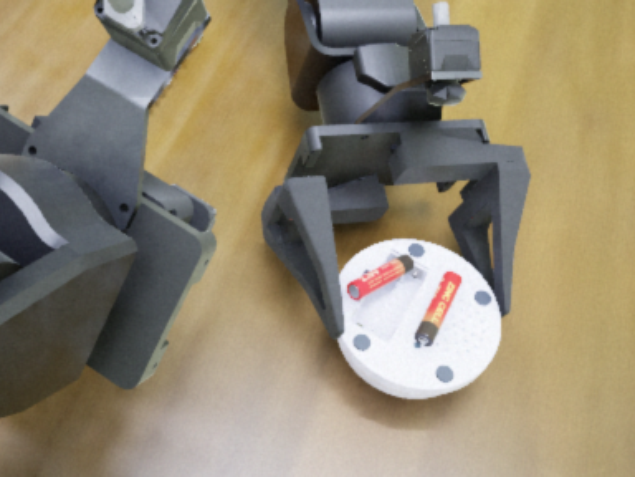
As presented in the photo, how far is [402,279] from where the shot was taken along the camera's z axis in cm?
42.6

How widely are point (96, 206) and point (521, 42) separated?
429 millimetres

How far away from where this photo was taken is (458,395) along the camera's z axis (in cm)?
42.5

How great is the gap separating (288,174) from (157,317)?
17.9 centimetres

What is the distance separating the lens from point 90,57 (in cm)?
51.9

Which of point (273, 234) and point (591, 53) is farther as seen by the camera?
point (591, 53)

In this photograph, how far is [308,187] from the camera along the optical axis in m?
0.38

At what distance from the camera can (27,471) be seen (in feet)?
1.21

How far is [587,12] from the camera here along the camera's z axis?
626 millimetres

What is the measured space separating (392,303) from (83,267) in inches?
9.00

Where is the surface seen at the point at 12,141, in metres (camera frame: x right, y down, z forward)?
(-0.109, -0.035, 0.273)

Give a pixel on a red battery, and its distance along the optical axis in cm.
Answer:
[364,282], 39.4 cm

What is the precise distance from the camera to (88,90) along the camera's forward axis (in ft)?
0.85

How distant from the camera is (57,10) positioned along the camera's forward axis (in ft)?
1.76

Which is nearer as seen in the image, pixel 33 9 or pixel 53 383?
pixel 53 383

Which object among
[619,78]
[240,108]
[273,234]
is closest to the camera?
[273,234]

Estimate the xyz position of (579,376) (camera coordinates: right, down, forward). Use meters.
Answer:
(0.149, 0.079, 0.443)

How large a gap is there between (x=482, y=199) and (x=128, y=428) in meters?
0.22
